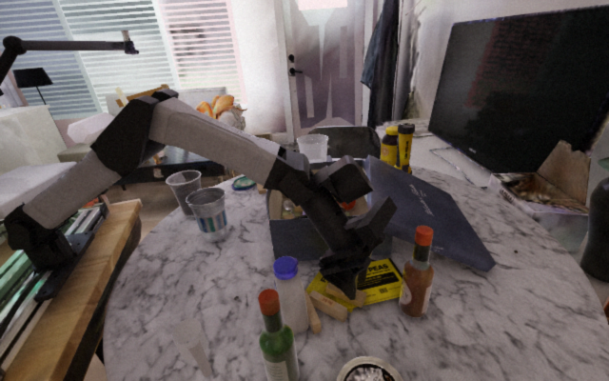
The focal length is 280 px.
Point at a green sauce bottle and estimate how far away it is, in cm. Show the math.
Position in the image: (283, 358)
Opposite edges: (259, 347), (294, 342)
Size in pixels = sqrt((294 - 259)^2 + (347 - 342)^2) = 35 px
True size ≈ 4.7 cm
Distance from the camera = focal length * true size / size in pixels = 280 * 4.7 / 35 = 37.6 cm
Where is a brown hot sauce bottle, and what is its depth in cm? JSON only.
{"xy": [418, 306], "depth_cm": 48.0}
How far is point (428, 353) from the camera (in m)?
0.441
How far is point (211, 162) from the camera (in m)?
2.197
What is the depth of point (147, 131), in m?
0.389
